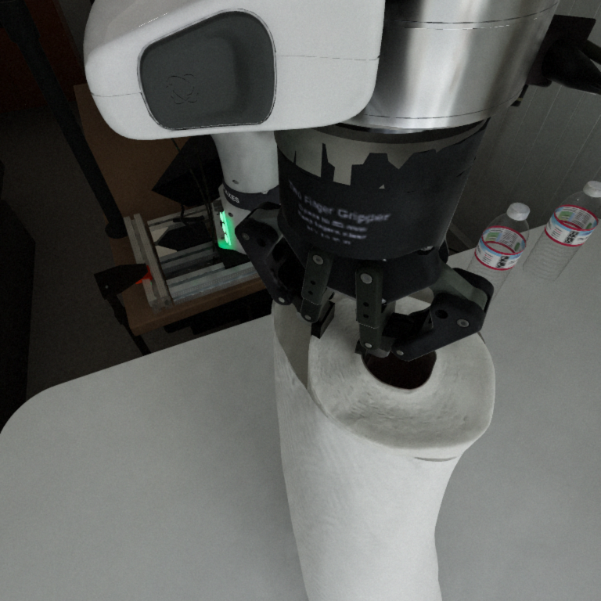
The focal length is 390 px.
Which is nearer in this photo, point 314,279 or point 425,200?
point 425,200

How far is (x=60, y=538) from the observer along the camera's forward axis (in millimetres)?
467

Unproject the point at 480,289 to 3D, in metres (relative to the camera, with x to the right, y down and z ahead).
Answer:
(0.083, -0.005, 0.178)

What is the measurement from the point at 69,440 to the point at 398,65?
2.052 ft

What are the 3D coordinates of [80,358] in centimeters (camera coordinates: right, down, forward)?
(-85.4, 22.3, 149.8)

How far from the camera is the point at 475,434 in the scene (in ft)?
0.697

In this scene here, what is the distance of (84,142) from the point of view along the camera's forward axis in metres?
0.728

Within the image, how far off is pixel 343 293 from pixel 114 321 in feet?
5.309

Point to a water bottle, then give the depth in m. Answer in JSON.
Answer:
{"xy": [541, 258], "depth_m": 0.685}

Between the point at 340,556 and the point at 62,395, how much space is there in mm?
506

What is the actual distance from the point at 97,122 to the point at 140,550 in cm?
124.1

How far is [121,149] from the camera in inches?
44.08

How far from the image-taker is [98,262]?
1.835 metres

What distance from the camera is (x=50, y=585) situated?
43.8cm

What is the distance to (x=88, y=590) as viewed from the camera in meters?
0.435

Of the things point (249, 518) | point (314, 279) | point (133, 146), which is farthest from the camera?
point (133, 146)

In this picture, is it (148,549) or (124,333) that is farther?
(124,333)

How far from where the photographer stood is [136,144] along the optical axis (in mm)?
1137
